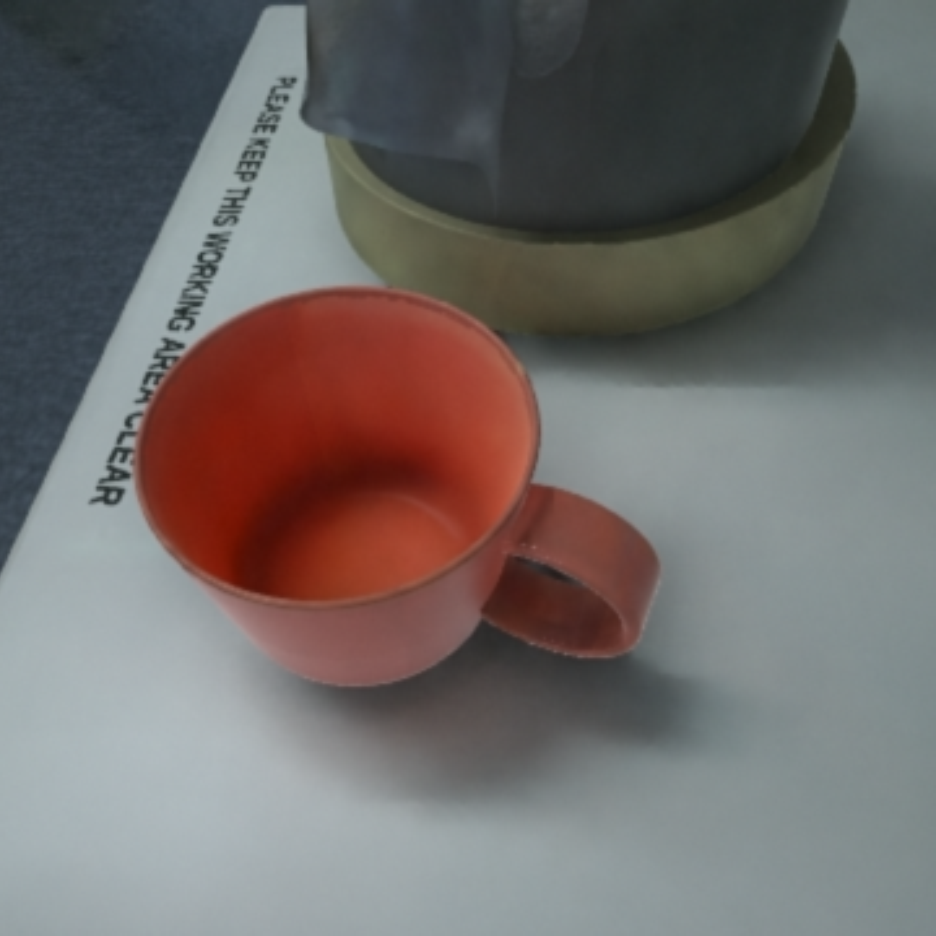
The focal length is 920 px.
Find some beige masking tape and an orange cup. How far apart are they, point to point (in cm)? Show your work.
Beige masking tape: at (474, 263), depth ~ 18.3 cm
Orange cup: at (360, 456), depth ~ 17.2 cm
Difference in the image plane ~ 4.5 cm
Depth difference = 18.3 - 17.2 = 1.1 cm
Total distance = sqrt(difference in the image plane**2 + depth difference**2) = sqrt(4.5**2 + 1.1**2) = 4.6 cm
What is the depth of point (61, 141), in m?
1.61
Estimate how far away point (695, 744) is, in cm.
13.9
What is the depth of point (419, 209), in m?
0.18
